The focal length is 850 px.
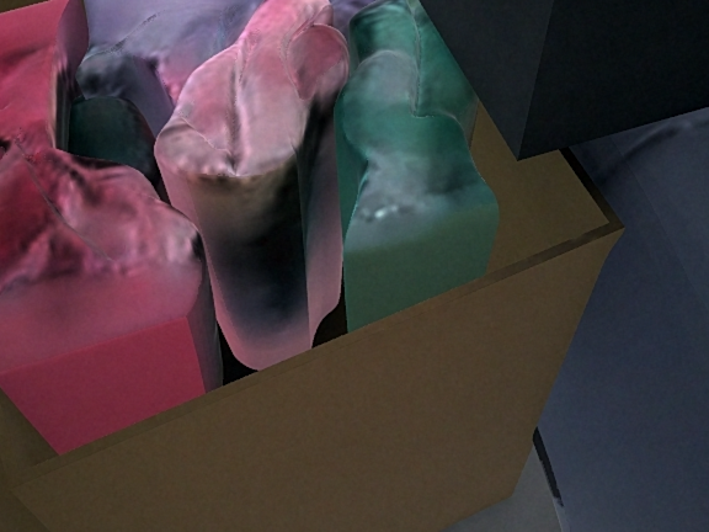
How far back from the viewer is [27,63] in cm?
40.8

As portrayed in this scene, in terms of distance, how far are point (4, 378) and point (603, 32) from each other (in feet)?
0.84

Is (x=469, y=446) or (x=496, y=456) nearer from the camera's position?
(x=469, y=446)

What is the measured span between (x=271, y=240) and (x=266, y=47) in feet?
0.29

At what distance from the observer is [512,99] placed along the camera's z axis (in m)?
0.34

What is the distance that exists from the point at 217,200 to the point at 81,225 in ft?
0.19

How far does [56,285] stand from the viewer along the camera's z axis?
1.103 ft

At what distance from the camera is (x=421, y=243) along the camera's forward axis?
1.135 ft

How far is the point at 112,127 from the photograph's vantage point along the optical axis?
420 mm

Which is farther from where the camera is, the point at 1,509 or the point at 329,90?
the point at 329,90

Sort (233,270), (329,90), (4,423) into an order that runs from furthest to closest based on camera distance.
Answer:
1. (233,270)
2. (329,90)
3. (4,423)

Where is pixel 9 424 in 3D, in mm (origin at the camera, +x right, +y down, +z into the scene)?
(-131, 60, 319)

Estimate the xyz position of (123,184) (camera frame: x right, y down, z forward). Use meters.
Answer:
(-0.099, -0.035, 0.364)

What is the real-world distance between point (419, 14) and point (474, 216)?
12.9 centimetres

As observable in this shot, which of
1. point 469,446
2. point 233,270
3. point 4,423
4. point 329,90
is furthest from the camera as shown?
point 469,446

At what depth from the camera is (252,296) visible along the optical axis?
430mm

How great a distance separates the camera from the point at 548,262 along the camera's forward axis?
35.6 centimetres

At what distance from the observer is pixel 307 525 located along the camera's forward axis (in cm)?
47.7

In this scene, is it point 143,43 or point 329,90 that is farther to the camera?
point 143,43

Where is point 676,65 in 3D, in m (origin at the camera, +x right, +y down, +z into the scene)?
(0.125, -0.077, 0.336)

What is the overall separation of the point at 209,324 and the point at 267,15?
0.488 feet

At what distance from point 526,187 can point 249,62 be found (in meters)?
0.15

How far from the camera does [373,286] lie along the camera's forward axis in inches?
14.33
